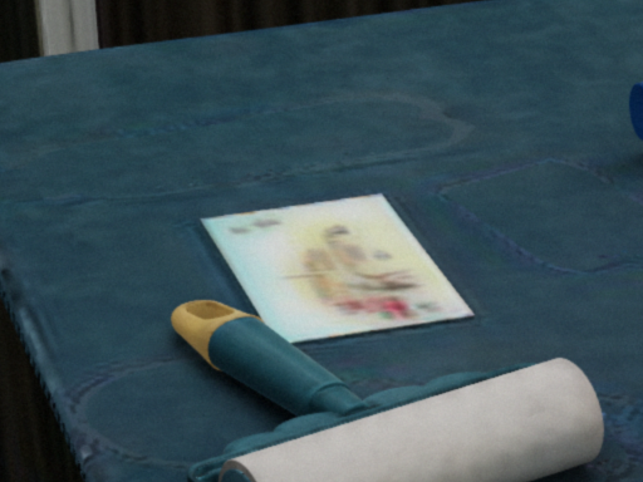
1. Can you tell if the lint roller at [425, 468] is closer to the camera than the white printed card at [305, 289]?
Yes
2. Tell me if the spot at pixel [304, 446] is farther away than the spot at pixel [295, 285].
No
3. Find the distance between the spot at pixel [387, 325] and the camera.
Roughly 1.37m.
